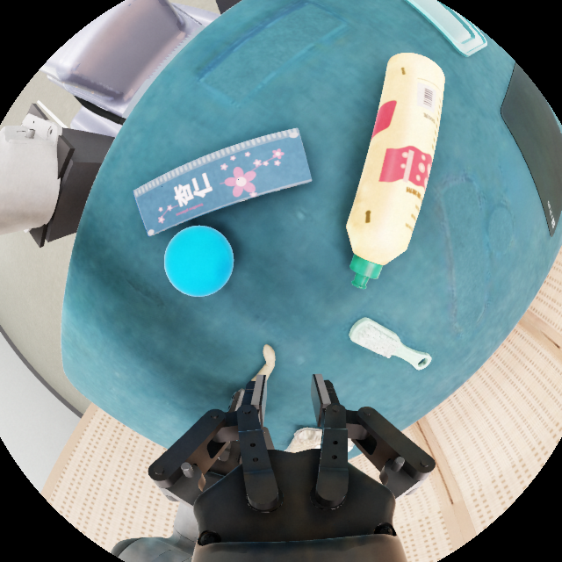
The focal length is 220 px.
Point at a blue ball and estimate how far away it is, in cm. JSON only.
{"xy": [197, 258], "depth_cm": 15.7}
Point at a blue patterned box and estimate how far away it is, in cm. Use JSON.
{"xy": [183, 185], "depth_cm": 16.7}
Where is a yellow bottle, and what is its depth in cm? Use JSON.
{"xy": [373, 238], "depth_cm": 15.7}
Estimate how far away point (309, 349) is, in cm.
26.4
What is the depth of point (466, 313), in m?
0.251
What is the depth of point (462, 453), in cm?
31.6
